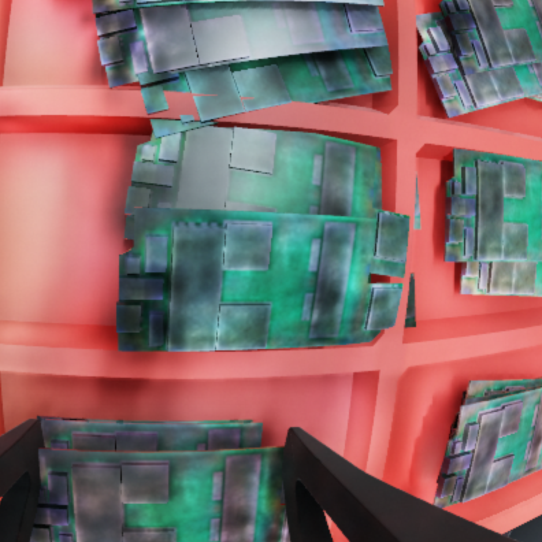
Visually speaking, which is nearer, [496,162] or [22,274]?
[22,274]

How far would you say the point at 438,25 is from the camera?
13.6 centimetres

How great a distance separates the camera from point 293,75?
123 millimetres

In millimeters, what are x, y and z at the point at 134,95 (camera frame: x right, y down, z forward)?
(-35, -48, 109)

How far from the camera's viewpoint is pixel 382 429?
0.447 feet

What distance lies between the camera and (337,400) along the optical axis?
0.467 ft

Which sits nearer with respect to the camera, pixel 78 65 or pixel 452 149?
pixel 78 65

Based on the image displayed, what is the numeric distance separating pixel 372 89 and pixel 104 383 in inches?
4.80

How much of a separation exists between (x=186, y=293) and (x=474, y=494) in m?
0.127

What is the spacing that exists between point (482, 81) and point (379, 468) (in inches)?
5.36

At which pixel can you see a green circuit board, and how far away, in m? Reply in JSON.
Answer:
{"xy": [137, 509], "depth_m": 0.104}

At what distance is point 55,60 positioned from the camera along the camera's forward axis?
4.35 inches

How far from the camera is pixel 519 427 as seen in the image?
14.8 cm

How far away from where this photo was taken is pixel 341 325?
0.130 m

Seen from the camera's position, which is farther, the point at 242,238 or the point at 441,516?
the point at 242,238

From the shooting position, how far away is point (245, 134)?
12.0 centimetres

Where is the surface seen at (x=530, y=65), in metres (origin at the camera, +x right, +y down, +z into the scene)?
(0.108, -0.078, 0.145)
